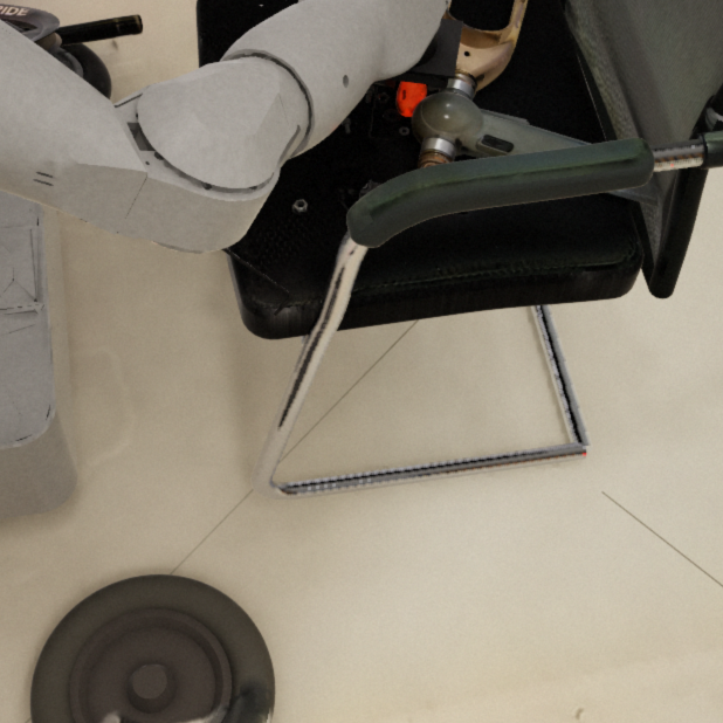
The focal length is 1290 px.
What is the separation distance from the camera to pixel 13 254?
1.598 meters

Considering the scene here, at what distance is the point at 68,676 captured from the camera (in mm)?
1534

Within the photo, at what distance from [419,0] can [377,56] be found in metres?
0.109

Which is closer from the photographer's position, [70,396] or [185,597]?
[185,597]

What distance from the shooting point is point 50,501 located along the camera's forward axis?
1.608 metres

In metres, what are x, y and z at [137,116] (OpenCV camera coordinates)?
(-0.157, -0.172, 0.902)

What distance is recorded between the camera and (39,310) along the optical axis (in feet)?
5.116

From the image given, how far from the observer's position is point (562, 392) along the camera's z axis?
1793 millimetres

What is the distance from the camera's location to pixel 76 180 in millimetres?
859

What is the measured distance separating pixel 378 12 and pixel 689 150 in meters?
0.321

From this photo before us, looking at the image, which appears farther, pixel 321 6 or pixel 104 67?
pixel 104 67

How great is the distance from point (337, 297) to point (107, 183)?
464 millimetres

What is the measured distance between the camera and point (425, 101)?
1.421 m

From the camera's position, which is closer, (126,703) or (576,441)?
(126,703)

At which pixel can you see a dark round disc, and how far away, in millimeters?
(124, 720), 1526 millimeters

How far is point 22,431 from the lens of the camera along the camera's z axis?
1.476 metres

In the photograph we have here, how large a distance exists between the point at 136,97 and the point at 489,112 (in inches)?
24.18

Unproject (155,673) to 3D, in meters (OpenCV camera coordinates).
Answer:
(-0.245, 0.369, 1.530)
